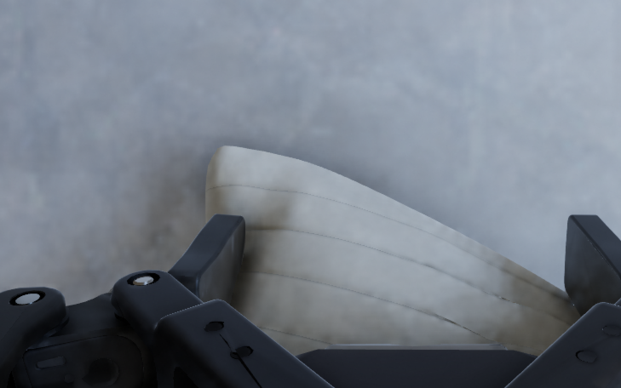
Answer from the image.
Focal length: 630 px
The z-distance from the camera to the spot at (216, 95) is 210 millimeters.
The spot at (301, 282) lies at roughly 152 millimeters from the camera.
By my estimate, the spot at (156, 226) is 226 millimeters from the camera.
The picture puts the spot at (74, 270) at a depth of 234 millimeters.
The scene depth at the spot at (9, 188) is 229 millimeters.
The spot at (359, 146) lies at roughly 212 millimeters from the camera.
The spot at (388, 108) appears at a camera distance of 207 millimeters.
